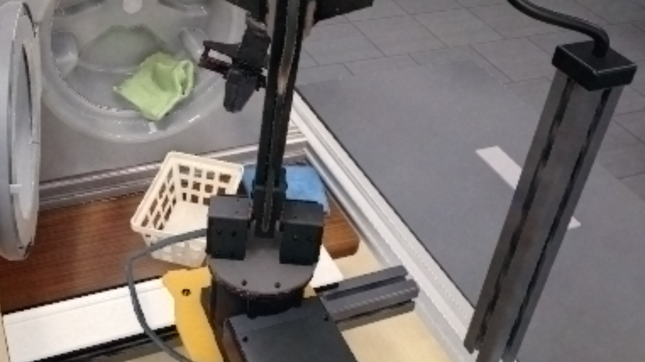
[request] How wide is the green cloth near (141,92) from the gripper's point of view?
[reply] roughly 84 mm
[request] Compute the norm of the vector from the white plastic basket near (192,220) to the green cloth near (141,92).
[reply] roughly 177 mm
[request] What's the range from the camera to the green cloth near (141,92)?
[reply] roughly 1014 mm
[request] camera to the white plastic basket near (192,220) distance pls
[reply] roughly 987 mm
